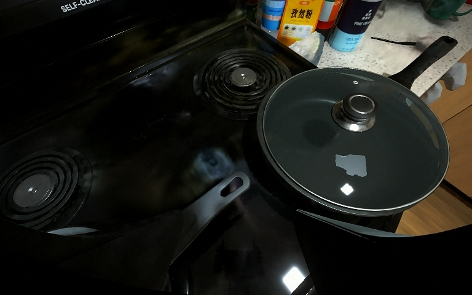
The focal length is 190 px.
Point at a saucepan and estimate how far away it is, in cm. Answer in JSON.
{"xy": [190, 225], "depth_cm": 21.5}
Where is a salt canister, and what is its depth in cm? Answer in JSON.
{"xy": [360, 20], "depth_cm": 50.4}
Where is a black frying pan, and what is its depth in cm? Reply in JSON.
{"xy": [268, 159], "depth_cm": 27.4}
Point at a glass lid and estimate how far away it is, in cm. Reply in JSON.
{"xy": [372, 115], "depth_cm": 25.4}
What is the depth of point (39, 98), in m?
0.381
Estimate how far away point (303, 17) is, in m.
0.503
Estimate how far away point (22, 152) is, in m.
0.373
